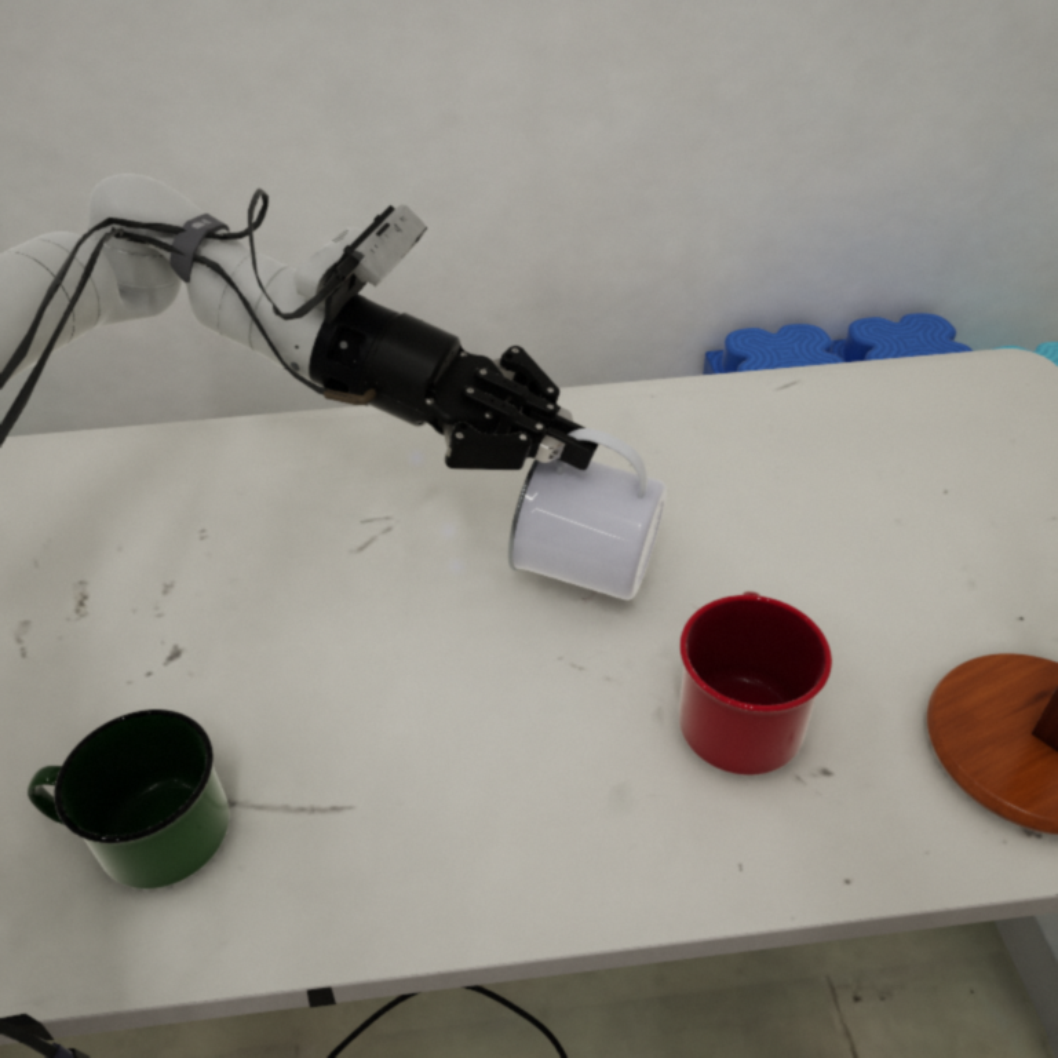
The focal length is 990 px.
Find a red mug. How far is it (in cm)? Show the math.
Pixel: (732, 714)
Edges: (711, 765), (777, 600)
Apparent size = sqrt((777 - 711)^2 + (765 - 600)^2) = 178 px
Physical size ≈ 12.5 cm
Depth = focal length * physical size / apparent size = 990 * 12.5 / 178 = 69.5 cm
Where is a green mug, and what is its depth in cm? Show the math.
Pixel: (113, 790)
Edges: (93, 731), (194, 873)
Apparent size = sqrt((194 - 93)^2 + (873 - 731)^2) = 174 px
Physical size ≈ 11.4 cm
Depth = focal length * physical size / apparent size = 990 * 11.4 / 174 = 64.9 cm
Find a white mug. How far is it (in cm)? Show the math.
Pixel: (584, 539)
Edges: (571, 582), (608, 433)
Apparent size = sqrt((608 - 571)^2 + (582 - 433)^2) = 154 px
Physical size ≈ 12.3 cm
Depth = focal length * physical size / apparent size = 990 * 12.3 / 154 = 79.1 cm
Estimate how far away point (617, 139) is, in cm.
104.7
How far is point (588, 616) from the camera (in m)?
0.814
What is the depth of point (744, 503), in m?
0.909
